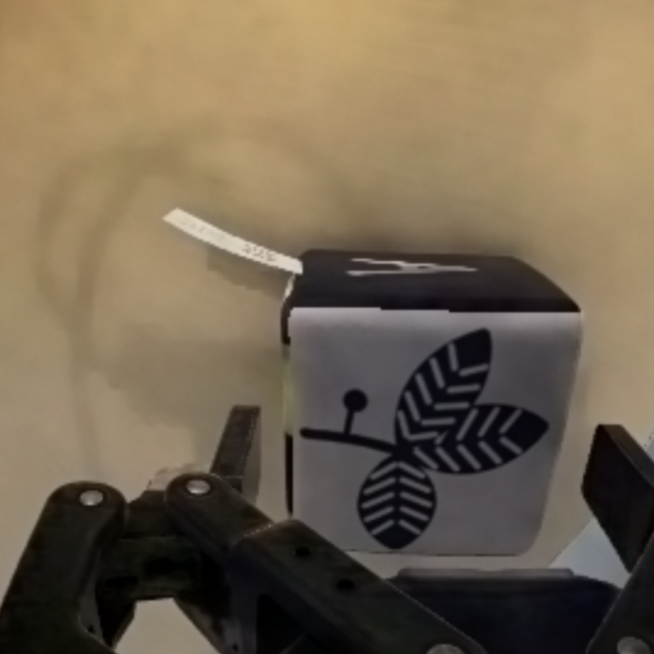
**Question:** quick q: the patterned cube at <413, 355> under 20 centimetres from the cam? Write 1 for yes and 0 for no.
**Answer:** 1

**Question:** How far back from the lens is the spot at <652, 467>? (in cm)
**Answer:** 12.9 centimetres

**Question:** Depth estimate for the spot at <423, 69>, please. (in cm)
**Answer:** 21.4 centimetres

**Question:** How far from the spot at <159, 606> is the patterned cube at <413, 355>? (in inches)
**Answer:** 8.1 inches

